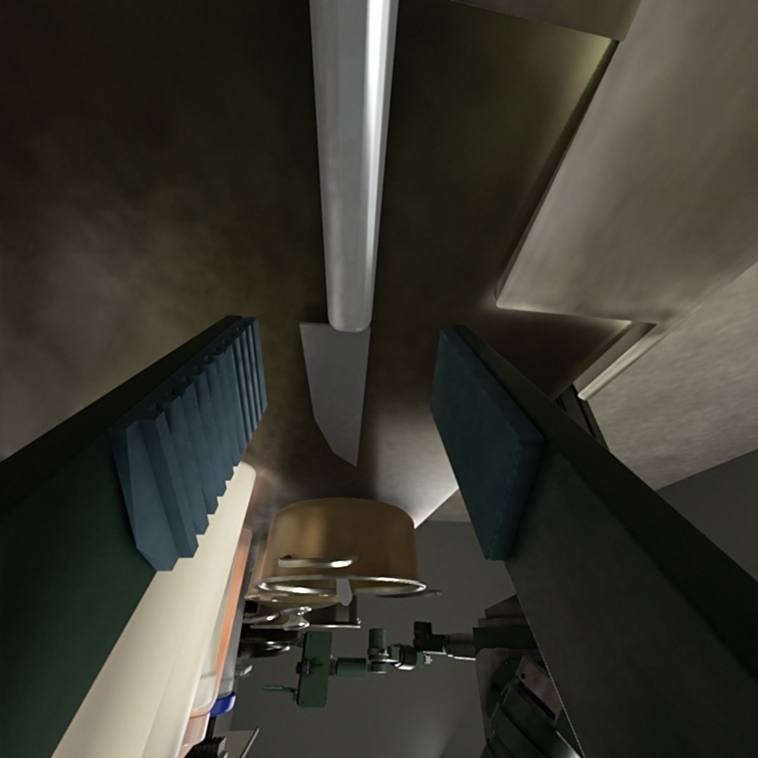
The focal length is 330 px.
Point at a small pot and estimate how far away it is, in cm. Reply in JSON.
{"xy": [350, 536], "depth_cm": 36.0}
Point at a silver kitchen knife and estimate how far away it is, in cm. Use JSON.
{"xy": [349, 202], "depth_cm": 10.6}
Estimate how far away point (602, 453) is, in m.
0.038
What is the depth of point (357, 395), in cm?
21.1
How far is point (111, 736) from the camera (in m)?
0.184
